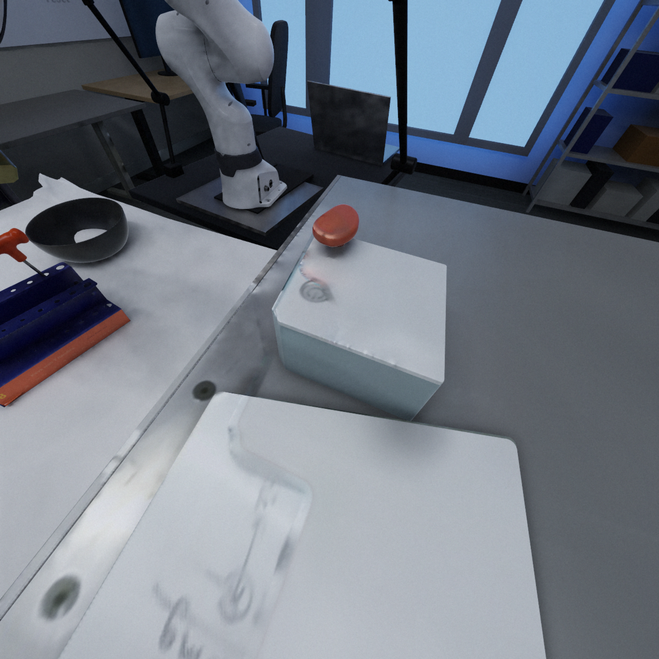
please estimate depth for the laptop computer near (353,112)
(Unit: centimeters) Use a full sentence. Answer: The distance between the lens and the laptop computer near (353,112) is 101.3 cm.
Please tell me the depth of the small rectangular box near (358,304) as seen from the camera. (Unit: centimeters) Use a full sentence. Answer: In this image, the depth of the small rectangular box near (358,304) is roughly 17.9 cm.
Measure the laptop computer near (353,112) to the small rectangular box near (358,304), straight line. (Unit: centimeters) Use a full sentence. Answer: The distance from the laptop computer near (353,112) to the small rectangular box near (358,304) is 115.6 cm.
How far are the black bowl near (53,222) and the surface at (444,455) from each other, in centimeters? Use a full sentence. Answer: In the real scene, the black bowl near (53,222) and the surface at (444,455) are separated by 83.2 cm, point to point.
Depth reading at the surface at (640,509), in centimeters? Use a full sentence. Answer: The estimated depth of the surface at (640,509) from the camera is 16.9 cm.
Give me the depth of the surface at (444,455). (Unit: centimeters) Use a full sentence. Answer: Along the camera's viewing axis, the surface at (444,455) is 16.7 cm out.
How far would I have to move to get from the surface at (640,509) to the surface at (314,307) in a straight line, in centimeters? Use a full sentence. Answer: The real-world distance between the surface at (640,509) and the surface at (314,307) is approximately 24.1 cm.
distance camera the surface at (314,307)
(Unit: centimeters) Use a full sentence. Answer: The camera is separated from the surface at (314,307) by 17.5 cm.
